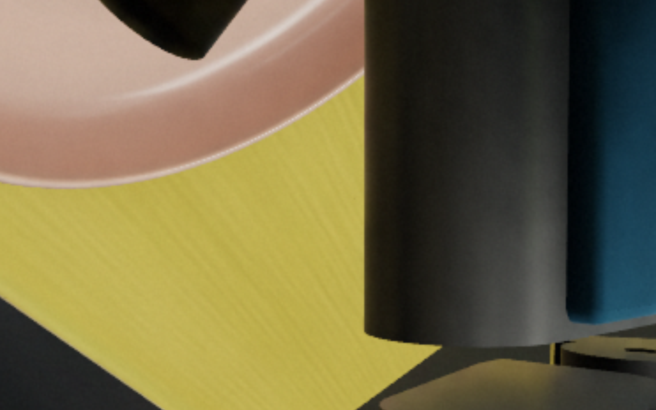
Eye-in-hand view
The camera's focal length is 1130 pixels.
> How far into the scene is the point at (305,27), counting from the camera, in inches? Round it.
14 in.
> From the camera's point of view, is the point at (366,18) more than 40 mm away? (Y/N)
Y.
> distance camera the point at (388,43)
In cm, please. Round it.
7 cm.
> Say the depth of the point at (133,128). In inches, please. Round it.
13 in.
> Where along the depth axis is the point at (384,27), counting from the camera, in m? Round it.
0.07 m.
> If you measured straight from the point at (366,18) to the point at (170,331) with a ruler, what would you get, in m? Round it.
0.41 m.
